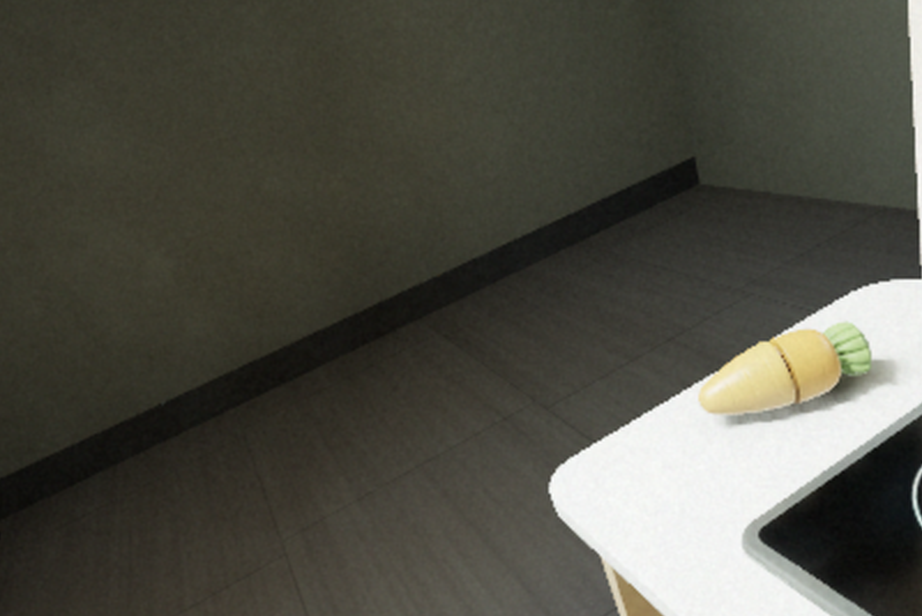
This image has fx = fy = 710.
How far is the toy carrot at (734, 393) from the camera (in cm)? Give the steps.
True size ~ 4.8 cm
Edge pixels: (703, 409), (785, 368)
Size in pixels = sqrt((785 - 703)**2 + (409 - 368)**2) = 92 px
Depth = focal length * true size / size in pixels = 710 * 4.8 / 92 = 37.0 cm
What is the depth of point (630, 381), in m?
1.546
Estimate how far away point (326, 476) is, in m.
1.574
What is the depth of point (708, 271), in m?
1.921
